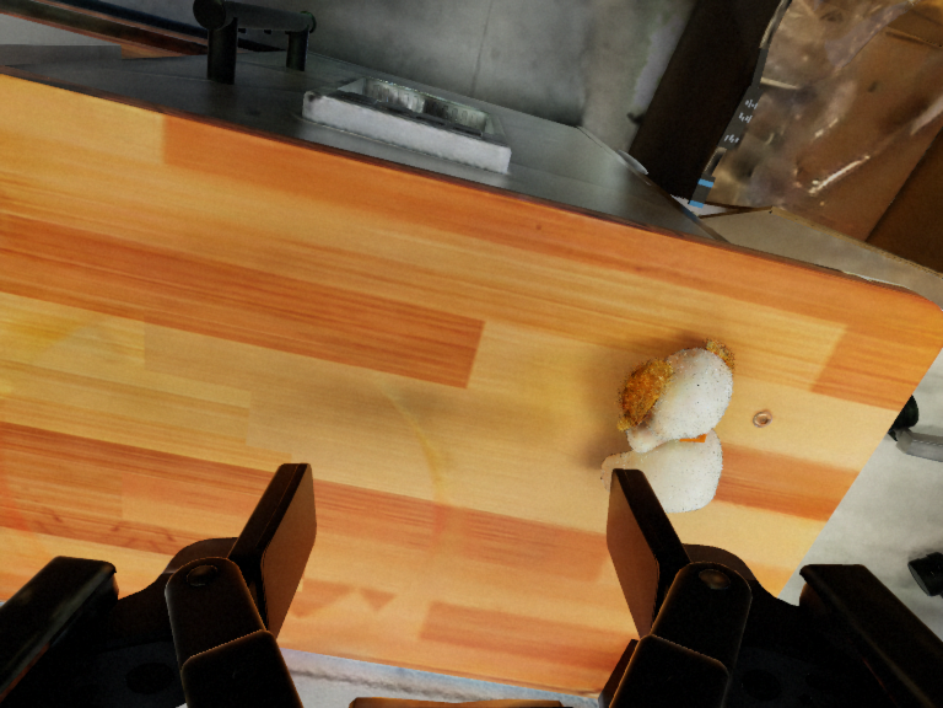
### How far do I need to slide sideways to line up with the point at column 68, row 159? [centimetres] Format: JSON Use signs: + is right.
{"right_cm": -13.0}

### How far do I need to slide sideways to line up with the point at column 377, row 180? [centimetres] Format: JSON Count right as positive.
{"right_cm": -2.9}

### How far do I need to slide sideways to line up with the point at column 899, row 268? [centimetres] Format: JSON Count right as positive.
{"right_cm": 31.9}

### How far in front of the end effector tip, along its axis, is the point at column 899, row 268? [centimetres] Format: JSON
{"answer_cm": 30.5}

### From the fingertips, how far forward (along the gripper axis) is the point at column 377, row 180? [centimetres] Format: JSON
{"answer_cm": 7.2}

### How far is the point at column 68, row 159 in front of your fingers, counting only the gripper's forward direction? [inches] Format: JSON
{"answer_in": 2.8}

